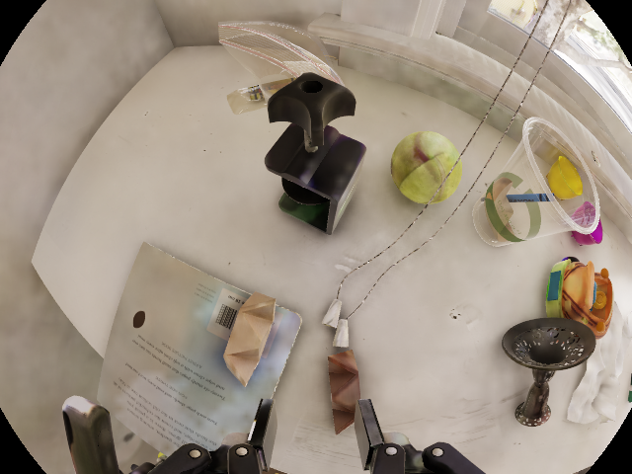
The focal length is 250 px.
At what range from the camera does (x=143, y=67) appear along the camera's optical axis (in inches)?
11.33

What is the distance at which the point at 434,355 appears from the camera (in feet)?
0.574

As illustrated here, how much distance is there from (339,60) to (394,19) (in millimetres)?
101

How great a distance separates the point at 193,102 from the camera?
0.262 m

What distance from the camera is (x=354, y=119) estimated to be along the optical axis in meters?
0.246

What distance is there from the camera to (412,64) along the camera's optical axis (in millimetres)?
215

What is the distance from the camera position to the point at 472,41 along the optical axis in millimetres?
196

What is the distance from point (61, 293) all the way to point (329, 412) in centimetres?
33.6

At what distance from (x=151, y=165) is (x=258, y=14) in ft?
0.829

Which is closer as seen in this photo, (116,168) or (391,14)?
(391,14)

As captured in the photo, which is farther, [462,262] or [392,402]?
[462,262]

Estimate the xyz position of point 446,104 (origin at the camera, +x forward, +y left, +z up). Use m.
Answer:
(0.260, -0.171, 0.174)

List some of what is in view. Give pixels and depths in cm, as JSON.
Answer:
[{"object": "black clamp", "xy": [306, 170], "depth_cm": 14.1}, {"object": "clear cup", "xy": [547, 162], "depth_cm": 14.4}, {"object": "dark metal candle holder", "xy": [546, 362], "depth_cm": 13.6}, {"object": "blind cord", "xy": [338, 340], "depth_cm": 17.1}, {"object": "orange toy car", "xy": [570, 298], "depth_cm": 14.3}]

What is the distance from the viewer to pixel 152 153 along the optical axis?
0.781 ft

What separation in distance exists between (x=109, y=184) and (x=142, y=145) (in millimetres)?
65

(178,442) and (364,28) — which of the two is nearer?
(178,442)

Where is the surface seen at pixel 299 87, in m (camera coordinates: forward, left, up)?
(0.099, 0.007, 0.068)

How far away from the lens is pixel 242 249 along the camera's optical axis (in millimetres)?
203
